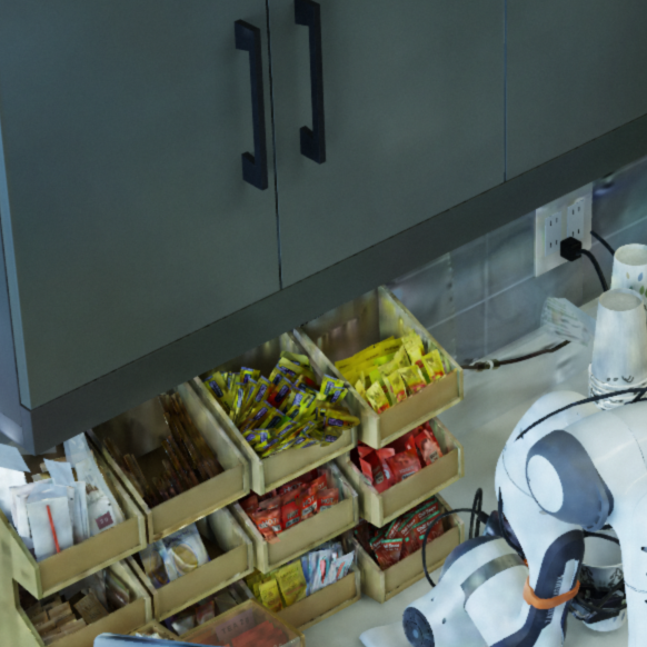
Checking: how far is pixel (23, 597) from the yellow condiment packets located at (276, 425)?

About 1.3ft.

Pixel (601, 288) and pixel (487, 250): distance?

About 1.0ft.

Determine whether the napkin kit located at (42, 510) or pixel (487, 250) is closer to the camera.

The napkin kit located at (42, 510).

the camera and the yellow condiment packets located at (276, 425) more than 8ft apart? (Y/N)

Y.

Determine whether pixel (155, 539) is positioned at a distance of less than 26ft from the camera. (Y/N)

Y.

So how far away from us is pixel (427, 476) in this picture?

About 12.9ft.

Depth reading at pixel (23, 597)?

About 12.2ft.

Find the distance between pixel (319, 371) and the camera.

About 12.6ft.

